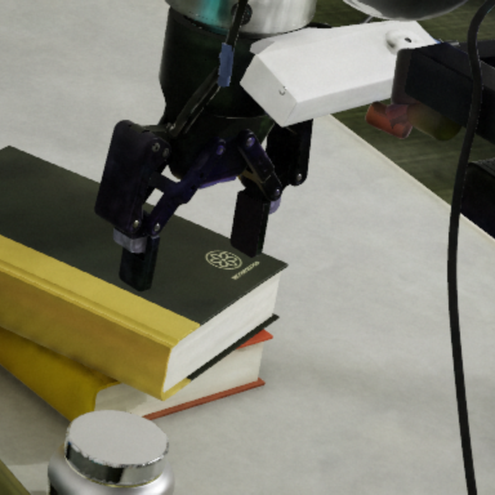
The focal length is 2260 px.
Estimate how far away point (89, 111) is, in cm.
196.9
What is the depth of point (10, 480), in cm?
145.0
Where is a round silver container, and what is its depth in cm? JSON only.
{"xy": [119, 456], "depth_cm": 137.4}
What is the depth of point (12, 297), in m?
1.510
